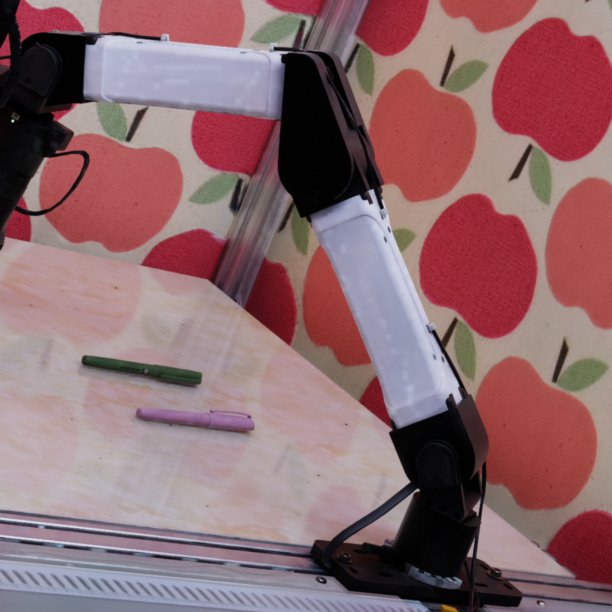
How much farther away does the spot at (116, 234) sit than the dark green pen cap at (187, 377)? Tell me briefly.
by 0.40 m
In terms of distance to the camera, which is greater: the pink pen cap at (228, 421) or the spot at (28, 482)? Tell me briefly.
the pink pen cap at (228, 421)
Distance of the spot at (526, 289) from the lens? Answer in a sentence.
The spot at (526, 289) sits about 2.29 m away.
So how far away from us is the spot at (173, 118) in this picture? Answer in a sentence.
It's 2.55 m away.
